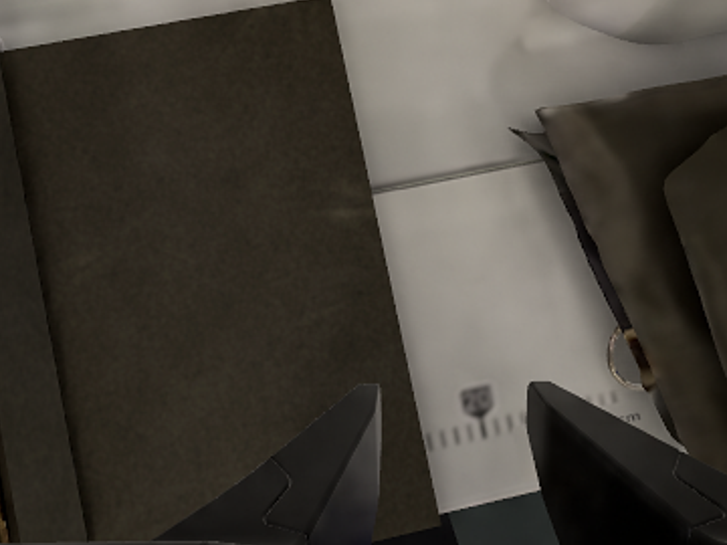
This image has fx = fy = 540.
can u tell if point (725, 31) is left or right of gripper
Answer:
Right.
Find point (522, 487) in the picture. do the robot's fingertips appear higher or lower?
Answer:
Higher.
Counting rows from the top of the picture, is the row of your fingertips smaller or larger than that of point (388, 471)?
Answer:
Smaller.
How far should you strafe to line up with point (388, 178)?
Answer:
15 millimetres to the left.
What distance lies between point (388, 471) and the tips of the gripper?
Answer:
95 millimetres.
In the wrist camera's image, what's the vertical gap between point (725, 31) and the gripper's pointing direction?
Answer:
87 millimetres up.
